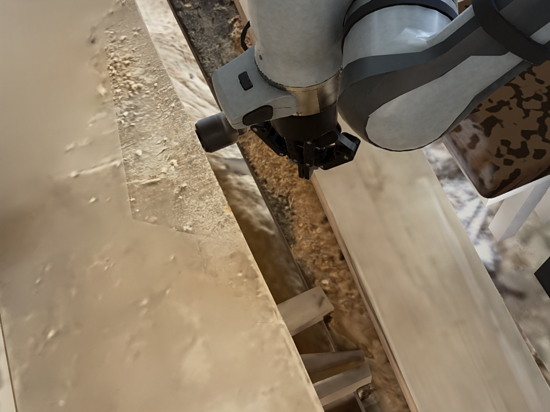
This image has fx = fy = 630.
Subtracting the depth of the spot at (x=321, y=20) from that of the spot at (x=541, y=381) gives 246 mm.
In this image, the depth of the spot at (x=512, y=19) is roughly 407 mm.
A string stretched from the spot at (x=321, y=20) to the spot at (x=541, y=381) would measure 520 mm.
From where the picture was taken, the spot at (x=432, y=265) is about 829 mm away.
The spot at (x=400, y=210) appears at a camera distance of 865 mm.
